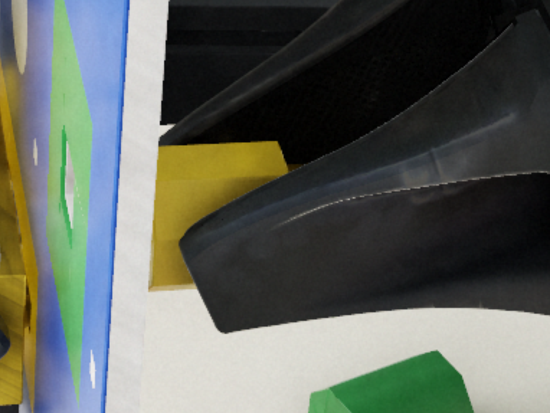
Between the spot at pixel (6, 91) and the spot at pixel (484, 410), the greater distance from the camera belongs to the spot at pixel (484, 410).
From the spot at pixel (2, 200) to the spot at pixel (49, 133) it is 0.05m.
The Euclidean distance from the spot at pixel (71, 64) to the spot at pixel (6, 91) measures 0.10m.
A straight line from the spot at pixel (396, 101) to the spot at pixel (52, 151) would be 0.10m long.
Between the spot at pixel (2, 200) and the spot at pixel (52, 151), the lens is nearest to the spot at pixel (52, 151).
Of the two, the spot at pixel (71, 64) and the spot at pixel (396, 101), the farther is the spot at pixel (396, 101).
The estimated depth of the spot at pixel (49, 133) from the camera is 0.31m.
